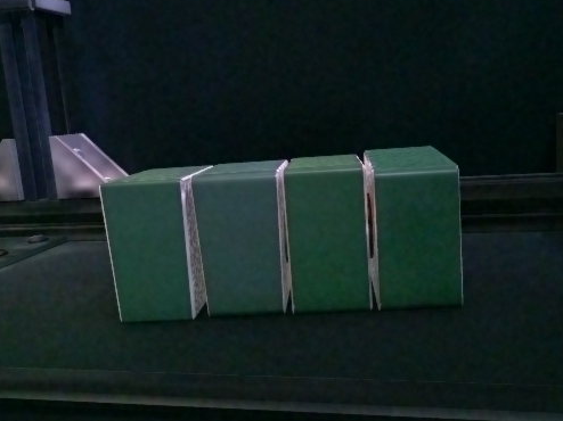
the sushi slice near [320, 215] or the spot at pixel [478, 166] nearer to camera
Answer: the sushi slice near [320, 215]
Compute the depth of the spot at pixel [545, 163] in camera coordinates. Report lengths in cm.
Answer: It's 23.6 cm away.
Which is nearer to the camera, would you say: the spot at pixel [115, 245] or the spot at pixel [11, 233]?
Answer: The spot at pixel [115, 245] is in front.
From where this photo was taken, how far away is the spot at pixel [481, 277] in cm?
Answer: 15.3 cm, roughly.
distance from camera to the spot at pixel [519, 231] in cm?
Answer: Roughly 19.7 cm.
